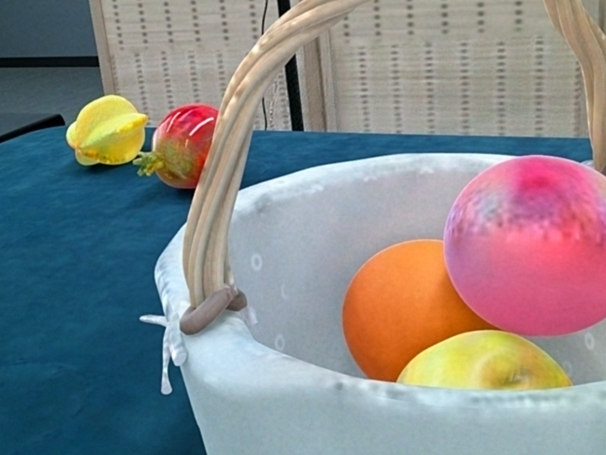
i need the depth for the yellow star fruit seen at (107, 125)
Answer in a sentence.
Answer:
Its depth is about 0.80m.
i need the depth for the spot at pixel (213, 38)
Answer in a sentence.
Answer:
Its depth is about 1.47m.
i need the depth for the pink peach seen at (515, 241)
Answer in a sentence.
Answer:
Its depth is about 0.27m.
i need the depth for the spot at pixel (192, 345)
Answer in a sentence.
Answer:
Its depth is about 0.25m.
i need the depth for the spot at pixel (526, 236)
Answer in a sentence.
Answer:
Its depth is about 0.27m.
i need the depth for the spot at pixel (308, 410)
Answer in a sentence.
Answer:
Its depth is about 0.22m.
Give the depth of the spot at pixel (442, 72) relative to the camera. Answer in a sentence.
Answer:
That's 1.31m.
